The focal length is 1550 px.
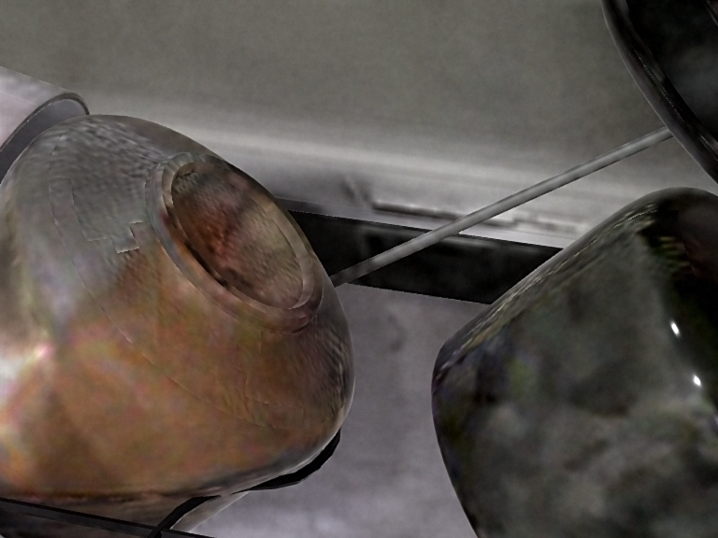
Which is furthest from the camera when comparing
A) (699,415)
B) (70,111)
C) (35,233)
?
(70,111)

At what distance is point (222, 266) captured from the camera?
0.275m

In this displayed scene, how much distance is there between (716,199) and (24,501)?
0.438 feet

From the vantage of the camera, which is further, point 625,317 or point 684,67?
point 684,67

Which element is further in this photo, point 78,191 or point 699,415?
point 78,191

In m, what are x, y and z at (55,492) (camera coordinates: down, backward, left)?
(0.039, -0.273, 0.053)

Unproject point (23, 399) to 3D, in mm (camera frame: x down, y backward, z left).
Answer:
(22, -265, 57)

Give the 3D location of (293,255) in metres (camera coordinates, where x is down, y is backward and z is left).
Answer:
(-0.003, -0.295, 0.013)

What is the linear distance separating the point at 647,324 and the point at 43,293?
0.099 meters

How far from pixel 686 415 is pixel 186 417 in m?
0.082

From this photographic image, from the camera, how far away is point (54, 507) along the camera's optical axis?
0.272m

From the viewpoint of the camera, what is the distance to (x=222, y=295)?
267 millimetres

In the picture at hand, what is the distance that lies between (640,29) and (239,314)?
0.090m

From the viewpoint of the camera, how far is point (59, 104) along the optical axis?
0.311m

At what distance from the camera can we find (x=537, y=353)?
25.5 centimetres

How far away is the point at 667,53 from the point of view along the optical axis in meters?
0.277

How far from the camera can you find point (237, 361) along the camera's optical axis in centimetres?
26.6

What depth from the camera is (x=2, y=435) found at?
0.885 ft

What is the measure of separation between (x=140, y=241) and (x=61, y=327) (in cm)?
2.1

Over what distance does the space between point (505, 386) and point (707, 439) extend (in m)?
0.037

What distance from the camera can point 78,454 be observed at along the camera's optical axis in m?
0.266

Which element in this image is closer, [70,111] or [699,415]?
[699,415]

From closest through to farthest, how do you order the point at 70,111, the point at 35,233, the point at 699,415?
the point at 699,415
the point at 35,233
the point at 70,111
